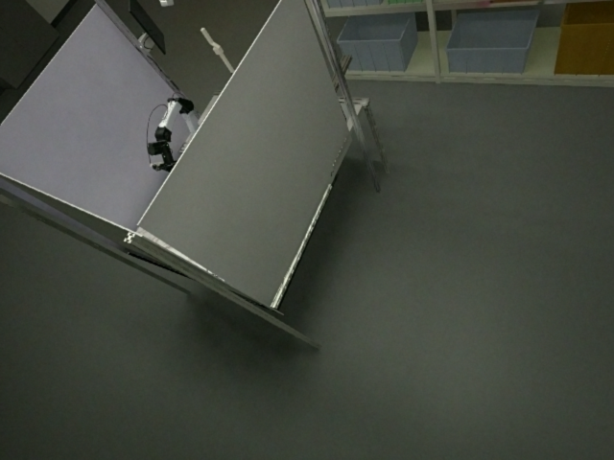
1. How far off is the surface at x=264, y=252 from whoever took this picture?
Around 1.83 m.
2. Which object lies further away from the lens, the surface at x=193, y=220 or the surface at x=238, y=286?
The surface at x=238, y=286.
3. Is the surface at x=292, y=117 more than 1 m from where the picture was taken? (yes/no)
Yes.
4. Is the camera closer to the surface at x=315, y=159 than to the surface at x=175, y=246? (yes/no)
No.
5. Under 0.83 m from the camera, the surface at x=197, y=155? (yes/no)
No.
